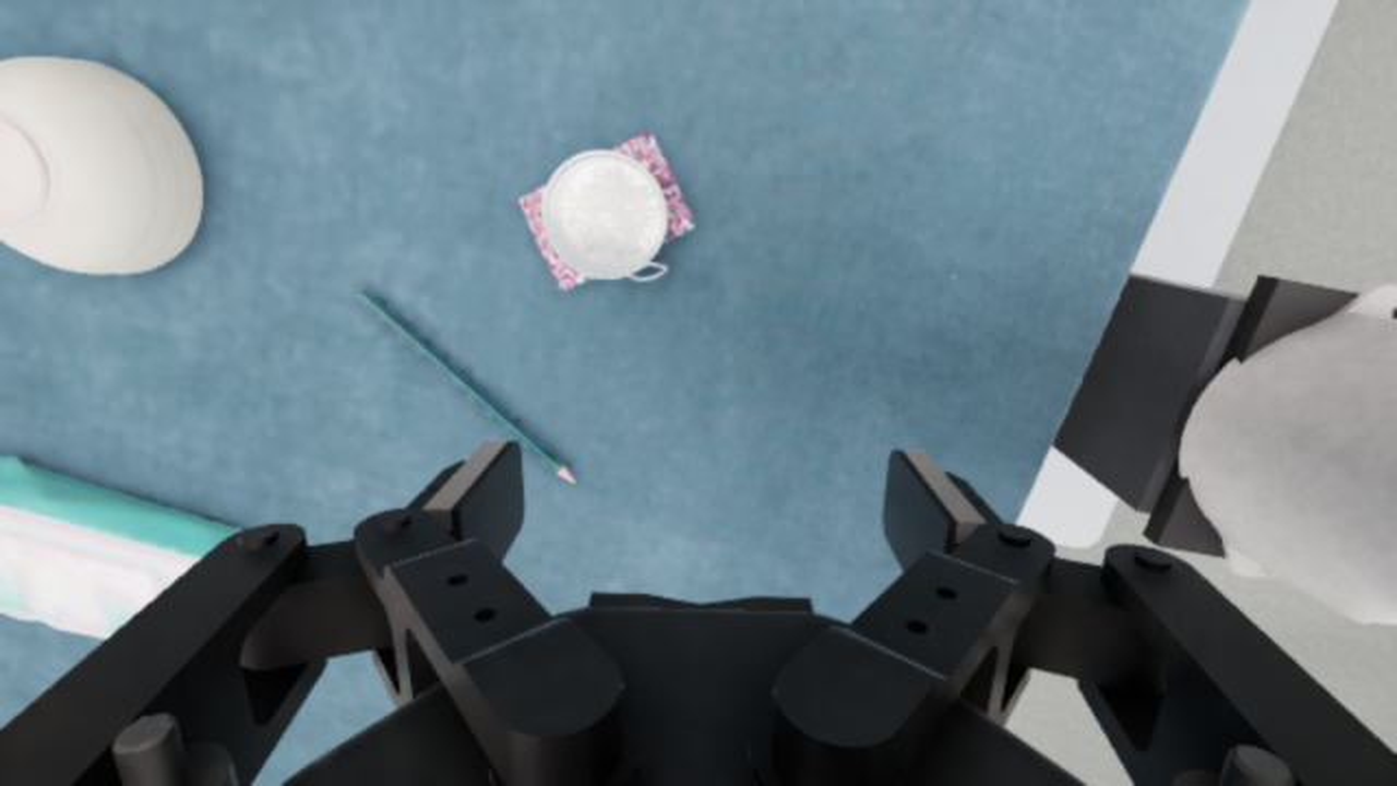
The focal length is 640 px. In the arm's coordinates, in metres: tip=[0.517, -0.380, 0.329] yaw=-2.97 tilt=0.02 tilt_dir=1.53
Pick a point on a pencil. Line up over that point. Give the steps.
Pencil: pixel (509, 422)
Where the gripper would land: (709, 304)
Error right in the image ~ -0.120 m
Error up in the image ~ -0.075 m
Image right, in the arm's axes = (cos(yaw), sin(yaw)) = (cos(-2.97), sin(-2.97)) = (-0.985, -0.171)
Image up, in the arm's axes = (-sin(yaw), cos(yaw)) = (0.171, -0.985)
Move = error right * image right + error up * image up = -0.120 * (-0.985, -0.171) + (-0.075) * (0.171, -0.985) = (0.105, 0.094) m
Target = tip + move = (0.517, -0.380) + (0.105, 0.094) = (0.622, -0.286) m
Distance to move = sqrt(0.105**2 + 0.094**2) = 0.141 m
Lined up to begin with (within 0.02 m)? 0.141 >= 0.02, so no
